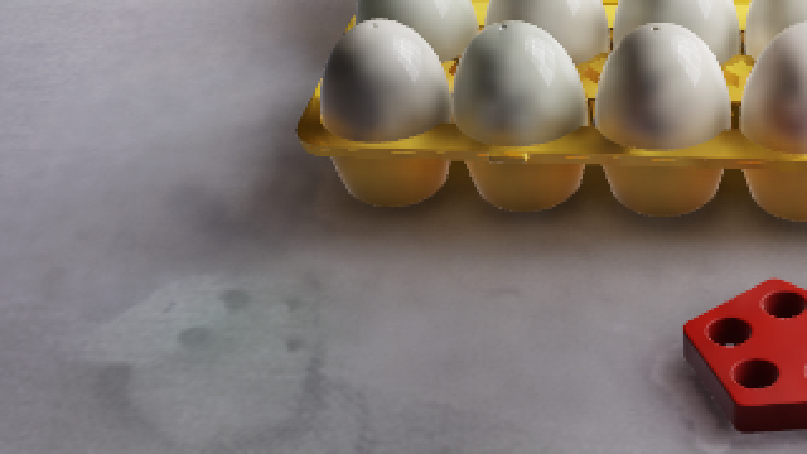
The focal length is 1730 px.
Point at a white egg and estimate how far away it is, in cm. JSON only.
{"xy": [412, 94], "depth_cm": 51.7}
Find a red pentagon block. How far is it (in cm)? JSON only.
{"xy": [757, 346], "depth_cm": 46.2}
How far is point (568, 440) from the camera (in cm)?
45.4
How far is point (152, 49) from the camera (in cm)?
64.0
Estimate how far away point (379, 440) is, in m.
0.459
